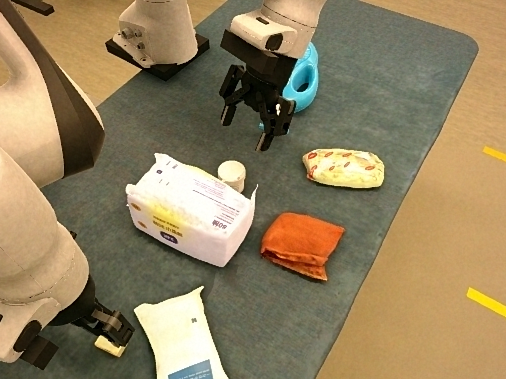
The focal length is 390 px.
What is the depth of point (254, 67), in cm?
55.6
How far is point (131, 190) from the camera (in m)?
0.649
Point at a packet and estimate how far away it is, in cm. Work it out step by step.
Location: (344, 162)
Opposite edges: (305, 164), (383, 172)
Size in pixels = √((383 - 305)² + (172 - 164)²) = 78 px
Physical size ≈ 15.5 cm
Depth = focal length × physical size / size in pixels = 390 × 15.5 / 78 = 77.5 cm
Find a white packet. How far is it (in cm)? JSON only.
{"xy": [193, 376], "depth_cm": 56.1}
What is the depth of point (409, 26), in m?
1.076
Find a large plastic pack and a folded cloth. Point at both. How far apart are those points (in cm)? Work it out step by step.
Large plastic pack: at (205, 214), depth ≈ 62.1 cm
Folded cloth: at (288, 245), depth ≈ 67.7 cm
Gap in the image plane ≈ 14.9 cm
Depth gap = 67.7 - 62.1 = 5.6 cm
Total distance = √(gap in the image plane² + depth gap²) = √(14.9² + 5.6²) = 15.9 cm
